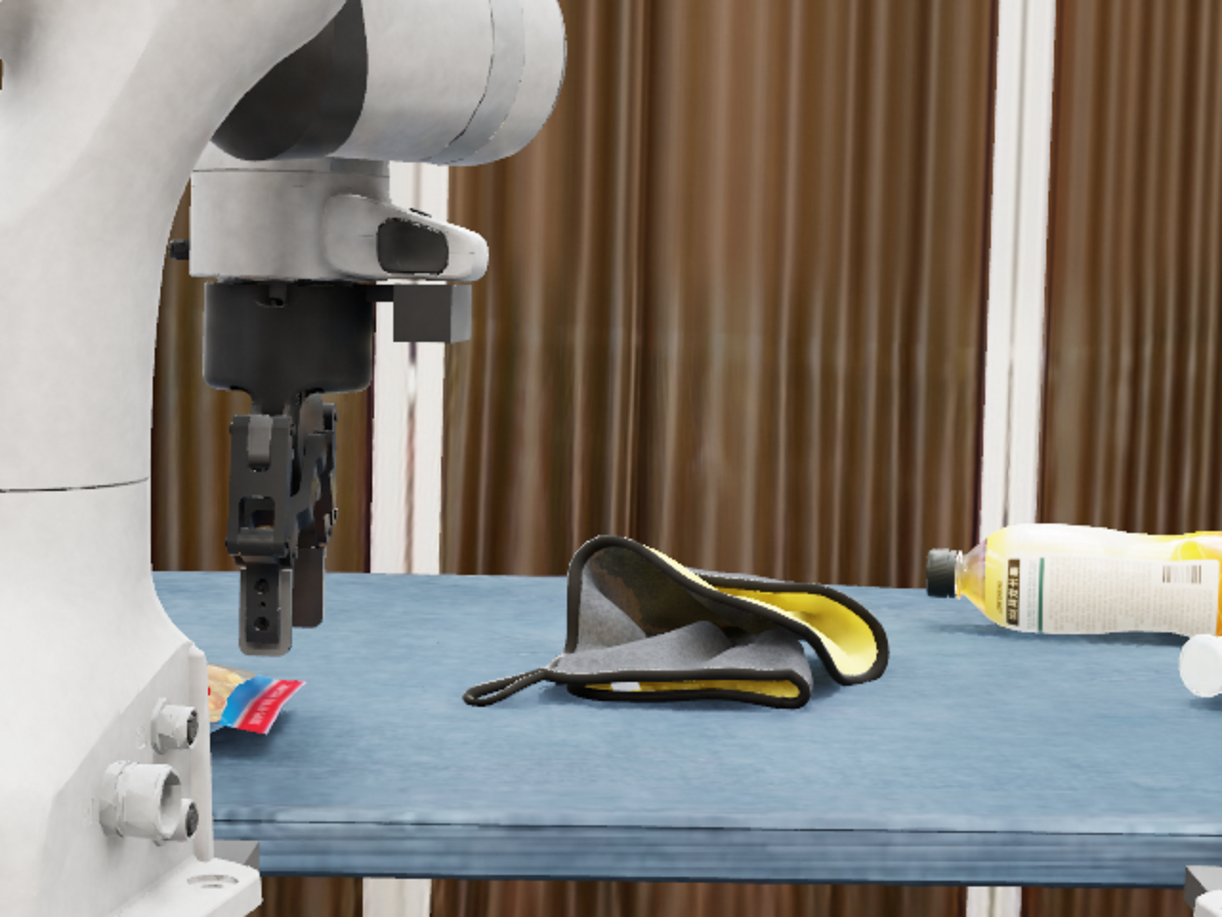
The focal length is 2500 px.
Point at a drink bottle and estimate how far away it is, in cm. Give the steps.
Pixel: (1062, 587)
Edge pixels: (1087, 633), (1090, 527)
Size in the image = √((1090 − 1087)² + (633 − 527)²) = 106 px
Actual size ≈ 6.3 cm
Depth = focal length × actual size ÷ size in the image = 2500 × 6.3 ÷ 106 = 148.6 cm
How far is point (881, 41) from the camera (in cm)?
204.7
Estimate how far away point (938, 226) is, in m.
2.065
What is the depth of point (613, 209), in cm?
202.8
